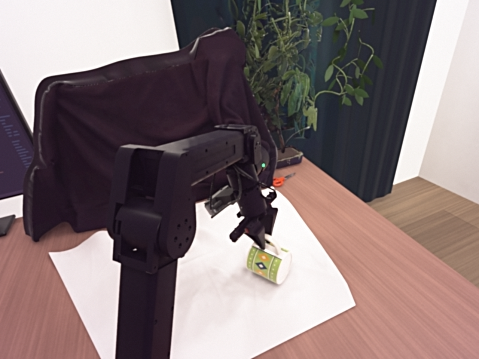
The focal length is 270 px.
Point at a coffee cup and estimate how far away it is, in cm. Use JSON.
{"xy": [278, 259], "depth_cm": 58.3}
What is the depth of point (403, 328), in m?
0.513
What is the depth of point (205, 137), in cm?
40.1
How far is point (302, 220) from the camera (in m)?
0.798
